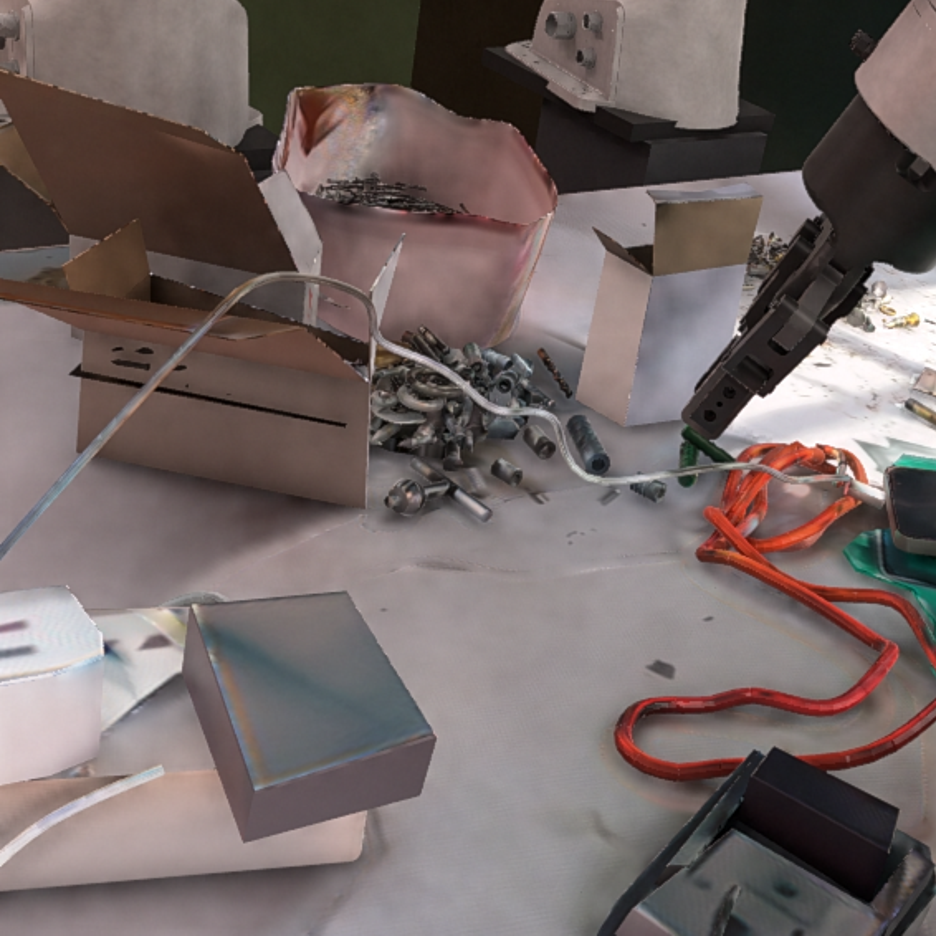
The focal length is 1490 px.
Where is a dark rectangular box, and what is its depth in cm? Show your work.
Position in the image: (316, 687)
Opposite edges: (202, 728), (398, 675)
Size in pixels = sqrt((398 - 202)^2 + (728 - 675)^2) = 203 px
Actual size: about 5.9 cm
Depth = focal length * actual size / size in pixels = 1490 * 5.9 / 203 = 43.3 cm
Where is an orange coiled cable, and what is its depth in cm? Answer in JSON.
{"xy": [804, 594], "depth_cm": 62.9}
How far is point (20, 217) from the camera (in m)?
0.96
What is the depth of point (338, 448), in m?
0.63
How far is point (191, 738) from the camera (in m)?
0.44
